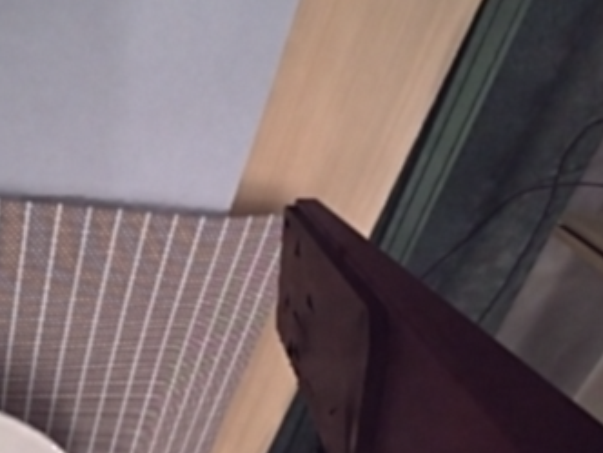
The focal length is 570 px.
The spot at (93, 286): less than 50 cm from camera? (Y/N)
Y
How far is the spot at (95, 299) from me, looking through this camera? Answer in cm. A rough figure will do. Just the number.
26
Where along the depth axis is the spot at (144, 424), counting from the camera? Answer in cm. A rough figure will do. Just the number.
31
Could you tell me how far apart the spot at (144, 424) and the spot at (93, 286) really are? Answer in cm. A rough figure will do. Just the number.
11
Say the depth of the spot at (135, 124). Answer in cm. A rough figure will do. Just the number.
22
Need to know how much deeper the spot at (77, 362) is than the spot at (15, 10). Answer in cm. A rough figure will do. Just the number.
9
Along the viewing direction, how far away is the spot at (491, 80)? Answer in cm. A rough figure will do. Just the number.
111
